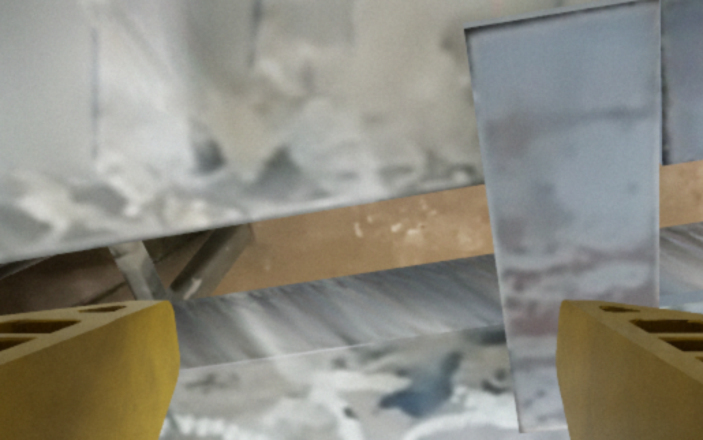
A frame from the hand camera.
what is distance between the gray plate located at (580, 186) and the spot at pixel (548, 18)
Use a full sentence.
A straight line from the gray plate located at (580, 186) to the spot at pixel (548, 18) would be 42 millimeters long.

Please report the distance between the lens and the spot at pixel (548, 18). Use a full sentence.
The camera is separated from the spot at pixel (548, 18) by 158 millimeters.

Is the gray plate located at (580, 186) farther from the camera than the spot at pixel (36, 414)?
Yes

